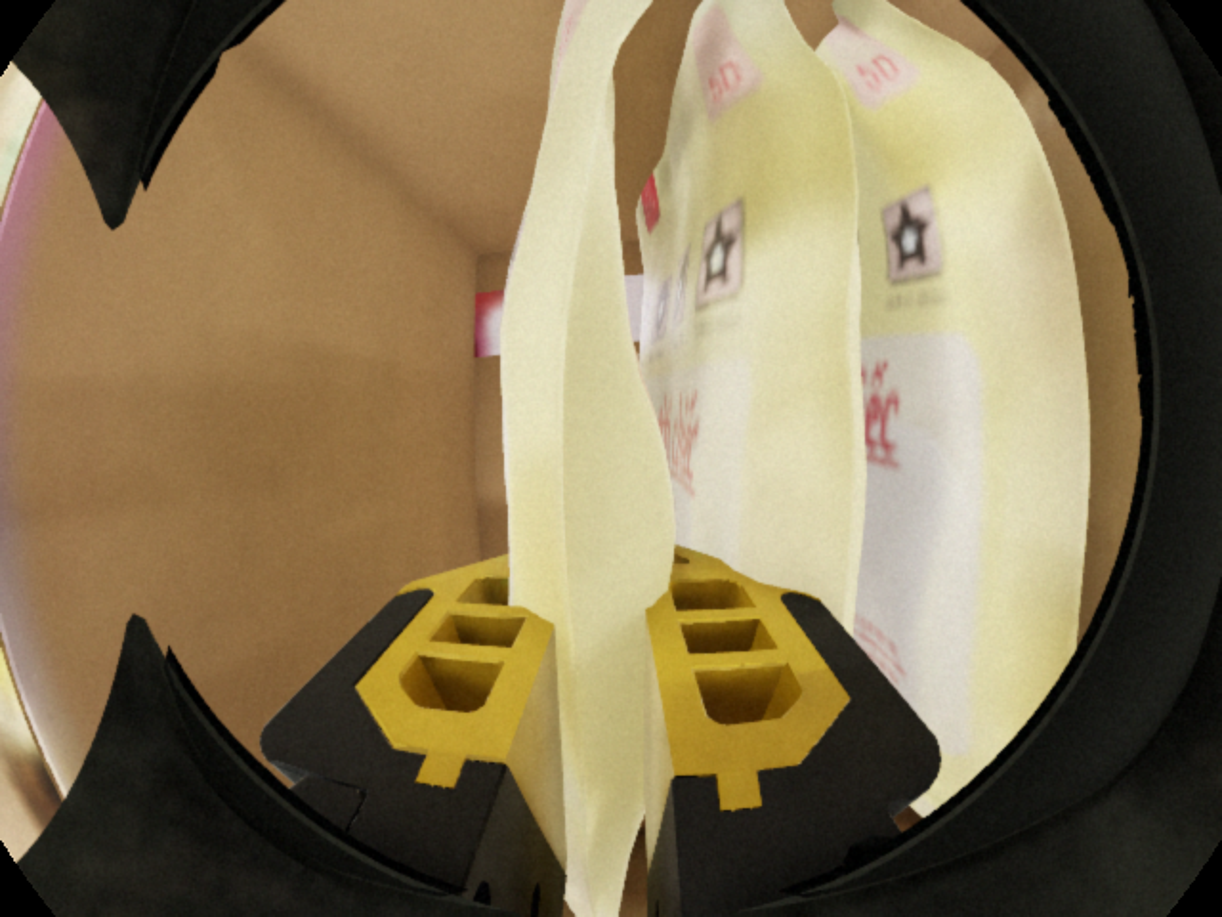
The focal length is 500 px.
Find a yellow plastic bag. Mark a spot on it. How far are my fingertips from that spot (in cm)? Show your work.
Where the fingertips would meet: pixel (608, 557), depth ≈ 9.8 cm
Yellow plastic bag: pixel (610, 493), depth ≈ 5.9 cm
Ahead = object depth - fingertip depth = 5.9 - 9.8 = -3.9 cm
Right of the fingertips ≈ 0.0 cm
Down from the fingertips ≈ -1.6 cm
Total distance = √(ahead² + right² + down²) = √((-3.9)² + 0.0² + (-1.6)²) = 4.2 cm
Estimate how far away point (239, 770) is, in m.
0.010
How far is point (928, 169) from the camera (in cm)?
6.5
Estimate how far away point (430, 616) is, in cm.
6.2
